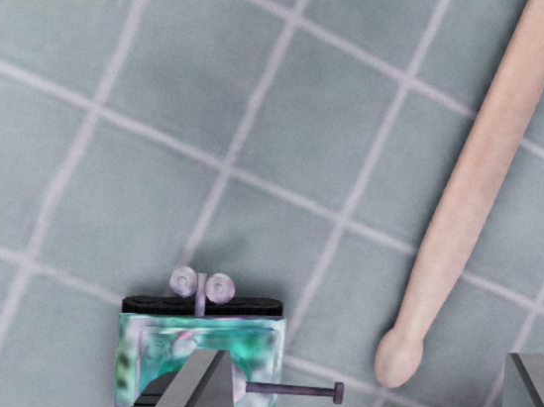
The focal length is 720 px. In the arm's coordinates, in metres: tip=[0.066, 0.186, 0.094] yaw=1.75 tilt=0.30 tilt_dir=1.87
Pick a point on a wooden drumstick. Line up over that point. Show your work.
Wooden drumstick: pixel (413, 318)
Where the gripper would land: (298, 300)
Offset right in the picture ≈ 0.033 m
Offset up in the picture ≈ -0.005 m
Picture right, in the arm's axes = (cos(yaw), sin(yaw)) = (cos(1.75), sin(1.75)) = (-0.178, 0.984)
Picture up, in the arm's axes = (-sin(yaw), cos(yaw)) = (-0.984, -0.178)
Move = offset right · picture right + offset up · picture up = 0.033 · (-0.178, 0.984) + (-0.005) · (-0.984, -0.178) = (-0.001, 0.033) m
New position = tip + move = (0.066, 0.186) + (-0.001, 0.033) = (0.065, 0.219) m
Length of the move = √((-0.001)² + 0.033²) = 0.033 m
Lined up to begin with (within 0.02 m)? 0.033 ≥ 0.02, so no
